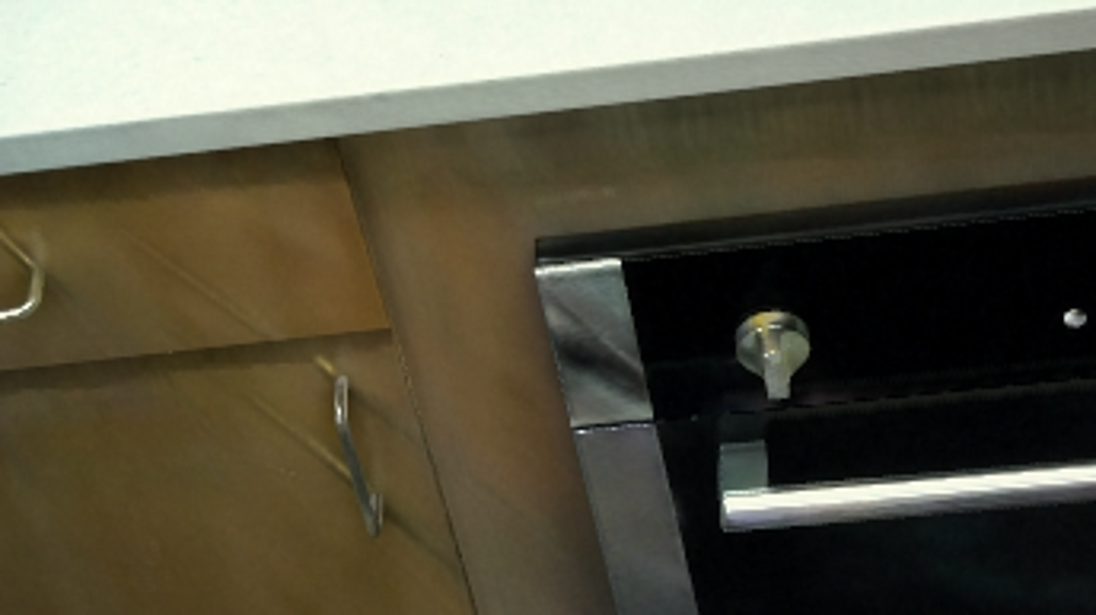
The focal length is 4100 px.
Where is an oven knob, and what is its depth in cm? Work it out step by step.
Position in the image: (766, 332)
Opposite edges: (772, 306), (772, 397)
Apparent span = 397 - 306 = 91 px
Real span ≈ 4.7 cm
Distance = focal length · real span / apparent span = 4100 · 4.7 / 91 = 211.8 cm
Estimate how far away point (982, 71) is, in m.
2.014
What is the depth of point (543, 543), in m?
2.303
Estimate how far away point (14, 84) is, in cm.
209.2
